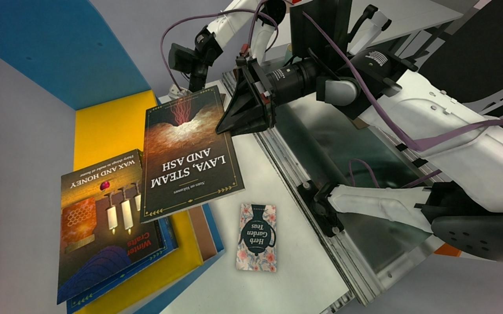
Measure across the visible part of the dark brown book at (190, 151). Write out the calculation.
True span ≈ 14.7 cm
Endpoints: (142, 164), (232, 140)
Span in pixels = √((232 − 142)² + (164 − 140)²) = 93 px
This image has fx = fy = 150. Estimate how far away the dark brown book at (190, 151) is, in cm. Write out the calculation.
Depth = focal length × true span ÷ span in pixels = 150 × 14.7 ÷ 93 = 23.7 cm
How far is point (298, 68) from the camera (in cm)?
22.7
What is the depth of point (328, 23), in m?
0.177
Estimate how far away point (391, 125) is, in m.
0.126
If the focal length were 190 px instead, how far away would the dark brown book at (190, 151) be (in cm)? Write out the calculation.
Depth = focal length × true span ÷ span in pixels = 190 × 14.7 ÷ 93 = 30.0 cm
